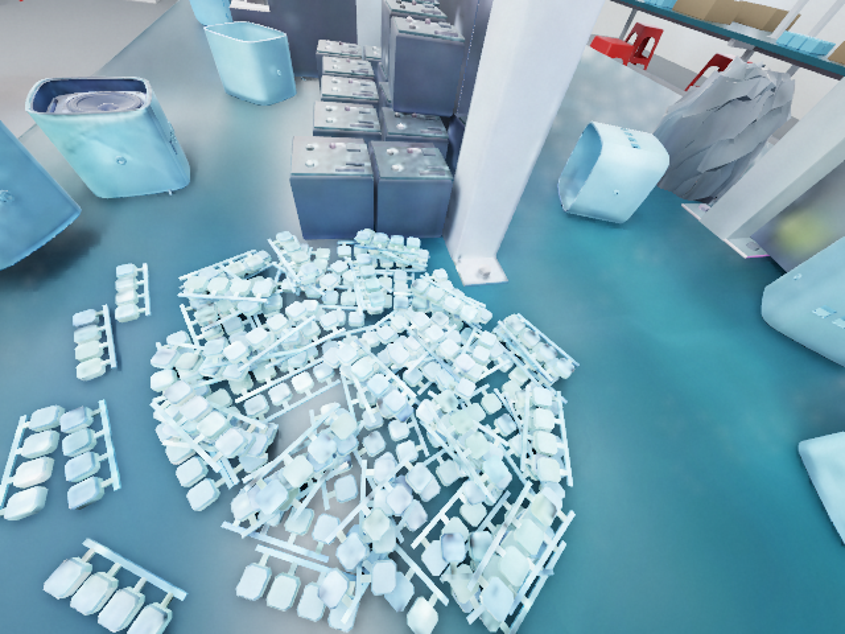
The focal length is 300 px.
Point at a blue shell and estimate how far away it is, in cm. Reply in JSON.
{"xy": [600, 172], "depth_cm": 28.8}
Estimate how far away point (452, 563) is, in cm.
13.0
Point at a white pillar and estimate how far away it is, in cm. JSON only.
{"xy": [528, 61], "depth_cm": 15.4}
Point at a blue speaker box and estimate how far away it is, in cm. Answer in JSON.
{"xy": [82, 122], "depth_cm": 21.3}
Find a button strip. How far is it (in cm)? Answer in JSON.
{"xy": [93, 598], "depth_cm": 11.4}
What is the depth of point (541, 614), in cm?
13.2
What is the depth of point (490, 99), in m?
0.174
